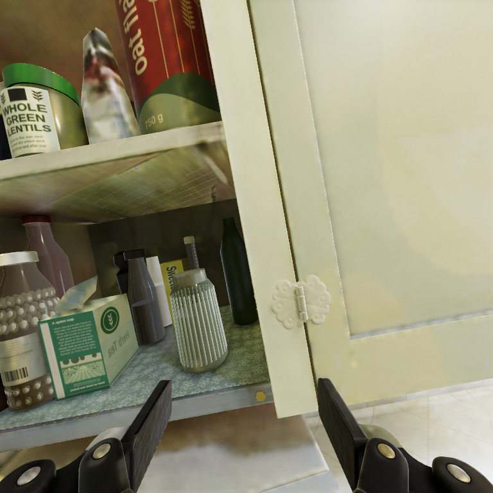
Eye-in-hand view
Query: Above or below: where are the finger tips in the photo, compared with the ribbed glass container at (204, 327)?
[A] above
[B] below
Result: [B]
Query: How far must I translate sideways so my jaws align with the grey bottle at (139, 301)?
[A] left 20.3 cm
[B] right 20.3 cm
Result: [A]
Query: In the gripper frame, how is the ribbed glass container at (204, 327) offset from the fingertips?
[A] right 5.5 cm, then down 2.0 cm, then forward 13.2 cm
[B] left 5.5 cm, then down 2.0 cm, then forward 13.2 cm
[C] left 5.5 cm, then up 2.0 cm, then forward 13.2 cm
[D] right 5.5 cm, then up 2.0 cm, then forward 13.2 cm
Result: [B]
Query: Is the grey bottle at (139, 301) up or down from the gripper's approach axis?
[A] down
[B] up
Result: [A]
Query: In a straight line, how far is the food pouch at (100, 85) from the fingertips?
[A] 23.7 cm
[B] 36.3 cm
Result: [B]
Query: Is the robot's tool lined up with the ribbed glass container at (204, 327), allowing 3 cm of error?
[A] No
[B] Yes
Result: [A]
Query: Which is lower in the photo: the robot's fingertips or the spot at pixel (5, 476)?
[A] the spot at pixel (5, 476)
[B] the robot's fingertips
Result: [A]
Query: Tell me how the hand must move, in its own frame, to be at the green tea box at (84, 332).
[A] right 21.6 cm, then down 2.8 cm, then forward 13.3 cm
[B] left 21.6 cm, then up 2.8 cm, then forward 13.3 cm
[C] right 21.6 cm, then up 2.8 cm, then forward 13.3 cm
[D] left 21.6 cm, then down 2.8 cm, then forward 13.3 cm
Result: [D]
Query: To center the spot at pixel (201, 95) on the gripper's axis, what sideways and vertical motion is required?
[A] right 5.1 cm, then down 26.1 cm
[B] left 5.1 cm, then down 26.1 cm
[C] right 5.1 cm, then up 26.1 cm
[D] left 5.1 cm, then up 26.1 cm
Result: [D]
